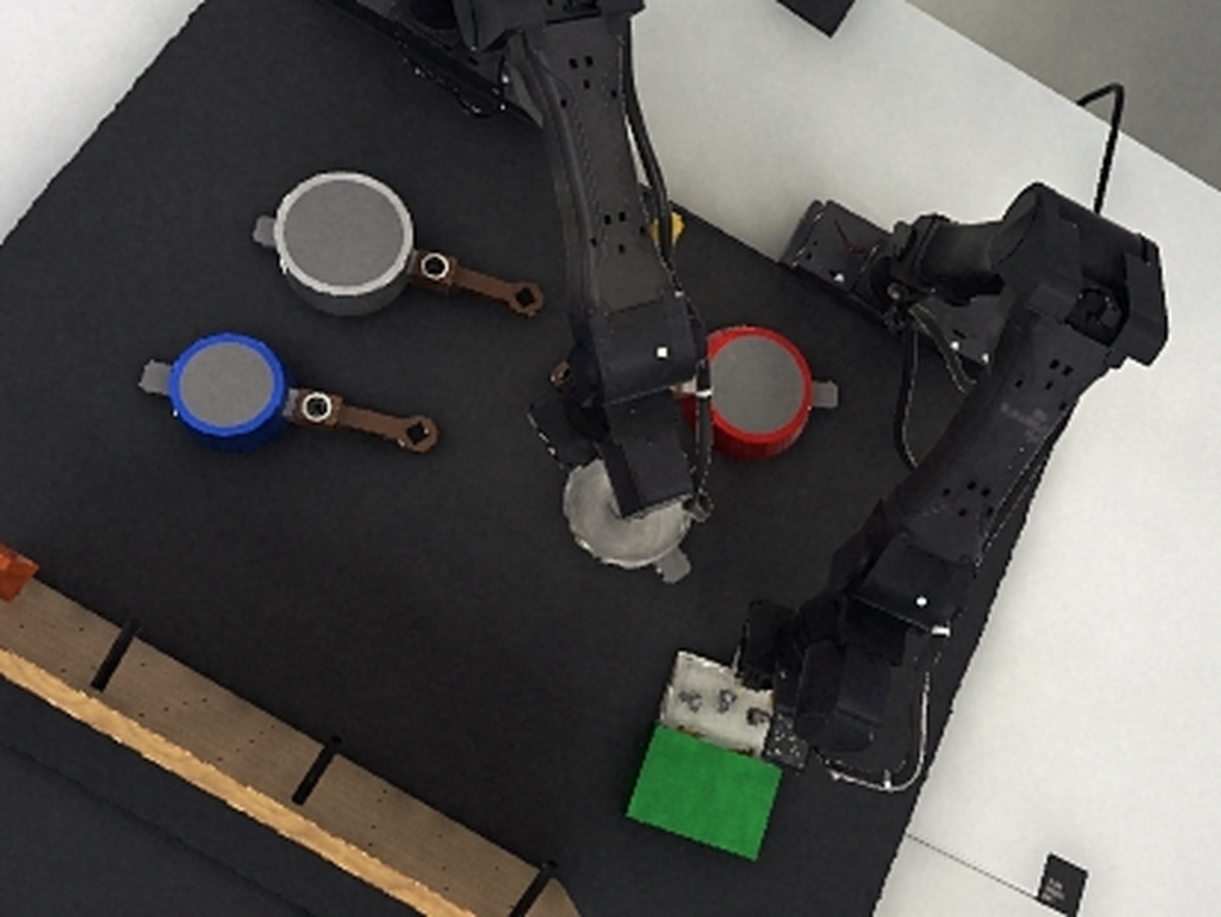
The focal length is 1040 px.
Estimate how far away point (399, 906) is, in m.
0.860
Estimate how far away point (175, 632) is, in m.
0.875
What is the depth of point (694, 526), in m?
1.011
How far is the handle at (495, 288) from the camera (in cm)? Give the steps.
Real size ~ 12.3 cm
Edges: (416, 266), (542, 302)
Size in pixels = sqrt((542 - 416)**2 + (302 - 266)**2) = 131 px
Distance = focal length * real size / size in pixels = 1040 * 12.3 / 131 = 97.6 cm
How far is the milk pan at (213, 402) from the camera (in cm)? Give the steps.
Real size ~ 10.7 cm
Edges: (185, 348), (277, 439)
Size in pixels = sqrt((277 - 185)**2 + (439 - 348)**2) = 129 px
Distance = focal length * real size / size in pixels = 1040 * 10.7 / 129 = 86.3 cm
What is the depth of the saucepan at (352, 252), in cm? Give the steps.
Real size ~ 12.7 cm
Edges: (300, 186), (391, 300)
Size in pixels = sqrt((391 - 300)**2 + (300 - 186)**2) = 146 px
Distance = focal length * real size / size in pixels = 1040 * 12.7 / 146 = 90.5 cm
